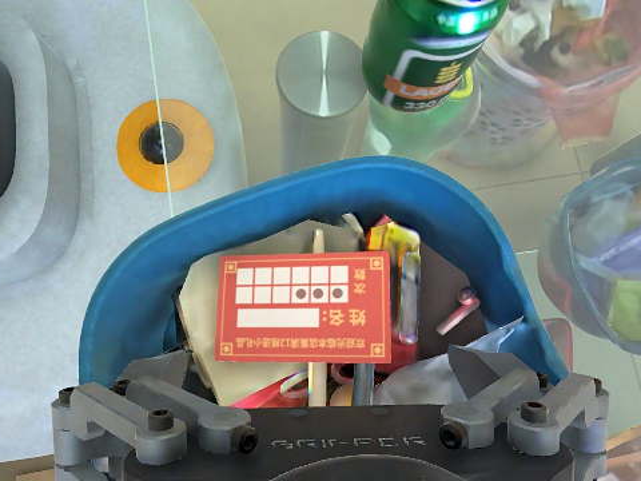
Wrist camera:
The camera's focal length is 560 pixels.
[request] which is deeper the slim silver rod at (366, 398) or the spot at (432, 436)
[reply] the slim silver rod at (366, 398)
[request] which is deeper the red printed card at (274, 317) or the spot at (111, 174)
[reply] the spot at (111, 174)
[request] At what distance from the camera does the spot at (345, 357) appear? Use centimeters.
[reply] 27.4 cm
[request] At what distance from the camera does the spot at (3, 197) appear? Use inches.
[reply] 17.5 in
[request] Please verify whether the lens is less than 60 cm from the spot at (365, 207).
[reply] yes
